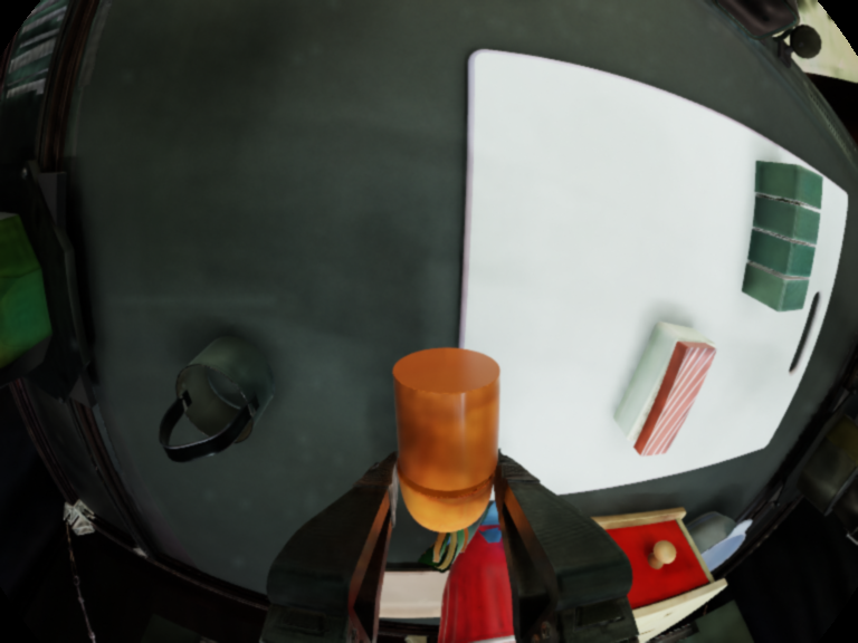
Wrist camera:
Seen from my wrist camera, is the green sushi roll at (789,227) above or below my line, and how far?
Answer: I'd say 108mm up.
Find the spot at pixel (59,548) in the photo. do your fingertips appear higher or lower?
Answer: The fingertips are higher in the photo.
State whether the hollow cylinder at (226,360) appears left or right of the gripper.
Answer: Going by the photo, left.
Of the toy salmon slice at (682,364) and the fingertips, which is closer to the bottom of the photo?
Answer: The fingertips are closer to the bottom edge than the toy salmon slice at (682,364).
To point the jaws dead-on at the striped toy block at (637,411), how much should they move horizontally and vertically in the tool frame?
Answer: The gripper should go 117mm right and 14mm down.
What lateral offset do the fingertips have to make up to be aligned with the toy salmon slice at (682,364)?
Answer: Should be 126mm right.
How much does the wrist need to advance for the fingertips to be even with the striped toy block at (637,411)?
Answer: Approx. 38mm.
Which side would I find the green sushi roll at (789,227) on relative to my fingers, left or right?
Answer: Right!
